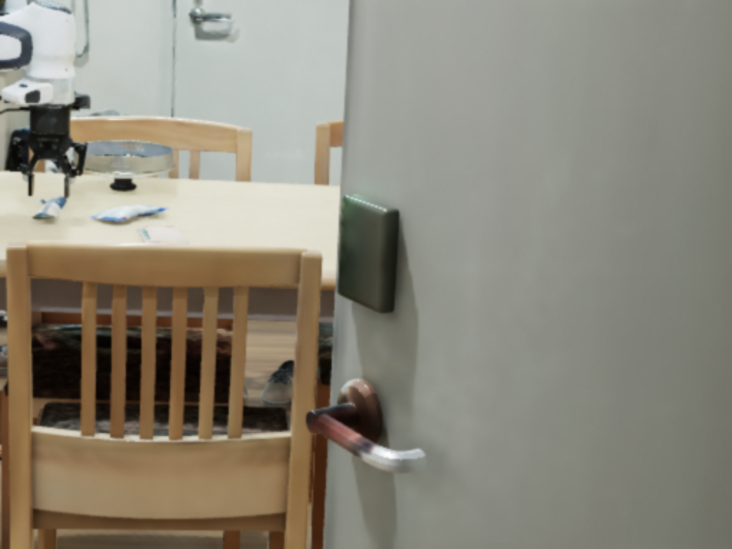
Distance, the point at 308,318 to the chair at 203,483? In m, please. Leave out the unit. 0.32
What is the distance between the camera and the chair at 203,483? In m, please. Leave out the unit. 2.60
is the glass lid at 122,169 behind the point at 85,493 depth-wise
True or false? True.
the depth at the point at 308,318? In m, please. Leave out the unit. 2.53
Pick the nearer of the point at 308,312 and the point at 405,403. point at 405,403
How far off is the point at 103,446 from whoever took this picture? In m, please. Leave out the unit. 2.56
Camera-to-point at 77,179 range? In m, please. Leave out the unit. 3.40
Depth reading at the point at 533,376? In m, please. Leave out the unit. 1.35
